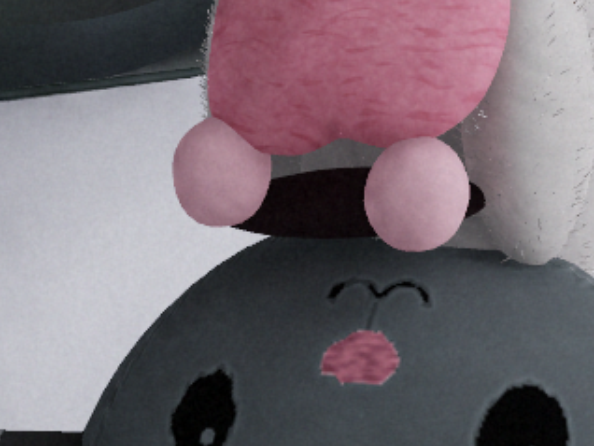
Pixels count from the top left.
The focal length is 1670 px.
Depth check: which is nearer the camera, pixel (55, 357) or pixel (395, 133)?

Pixel (395, 133).

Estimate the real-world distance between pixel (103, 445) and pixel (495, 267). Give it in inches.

About 1.5 inches.

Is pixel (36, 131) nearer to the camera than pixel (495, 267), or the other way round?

Pixel (495, 267).

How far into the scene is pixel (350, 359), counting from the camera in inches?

About 5.4 inches.

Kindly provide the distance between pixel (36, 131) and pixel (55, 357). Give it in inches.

About 1.2 inches.

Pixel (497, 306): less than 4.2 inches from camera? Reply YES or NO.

NO.

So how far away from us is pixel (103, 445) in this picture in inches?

About 5.9 inches.

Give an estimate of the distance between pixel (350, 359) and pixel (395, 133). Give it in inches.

About 0.7 inches.

